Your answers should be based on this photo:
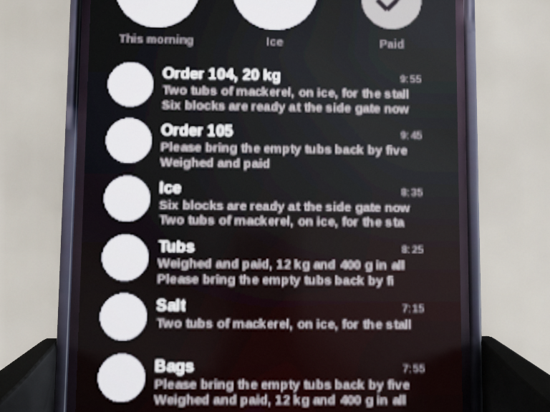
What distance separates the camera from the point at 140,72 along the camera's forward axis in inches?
4.16

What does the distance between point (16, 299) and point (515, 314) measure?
0.143 meters

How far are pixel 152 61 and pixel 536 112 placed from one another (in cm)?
12.7

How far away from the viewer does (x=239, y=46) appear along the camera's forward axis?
0.350 feet

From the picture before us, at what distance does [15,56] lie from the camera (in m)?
0.177

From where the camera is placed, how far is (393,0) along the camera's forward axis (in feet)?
0.356

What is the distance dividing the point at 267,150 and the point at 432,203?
3.1cm

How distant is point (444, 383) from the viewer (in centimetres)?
10.3

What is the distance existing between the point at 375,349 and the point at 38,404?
5.5cm

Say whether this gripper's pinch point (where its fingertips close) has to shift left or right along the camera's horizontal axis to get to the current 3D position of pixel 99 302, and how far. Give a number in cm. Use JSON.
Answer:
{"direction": "left", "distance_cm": 2.9}

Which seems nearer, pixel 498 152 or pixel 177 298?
pixel 177 298

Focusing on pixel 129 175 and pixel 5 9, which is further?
pixel 5 9

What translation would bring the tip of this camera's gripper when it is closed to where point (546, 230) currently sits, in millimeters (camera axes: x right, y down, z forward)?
(81, -21, 68)

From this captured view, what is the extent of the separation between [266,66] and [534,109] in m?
0.110

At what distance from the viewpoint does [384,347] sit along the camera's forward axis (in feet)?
0.338

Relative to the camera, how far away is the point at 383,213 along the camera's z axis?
10.5cm

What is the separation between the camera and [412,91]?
0.351 ft

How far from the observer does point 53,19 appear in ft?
0.587

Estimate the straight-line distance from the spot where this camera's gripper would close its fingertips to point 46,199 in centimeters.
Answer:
9.5

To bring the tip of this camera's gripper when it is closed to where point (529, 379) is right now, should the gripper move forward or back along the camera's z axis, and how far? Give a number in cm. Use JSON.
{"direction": "back", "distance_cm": 2.1}

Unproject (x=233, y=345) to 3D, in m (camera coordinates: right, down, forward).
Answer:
(-0.007, 0.024, 0.102)

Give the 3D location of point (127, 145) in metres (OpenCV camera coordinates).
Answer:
(-0.026, -0.011, 0.105)

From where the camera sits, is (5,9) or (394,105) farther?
(5,9)

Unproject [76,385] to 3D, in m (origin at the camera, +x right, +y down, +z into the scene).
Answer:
(-0.033, 0.030, 0.101)

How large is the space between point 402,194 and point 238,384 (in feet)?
0.143
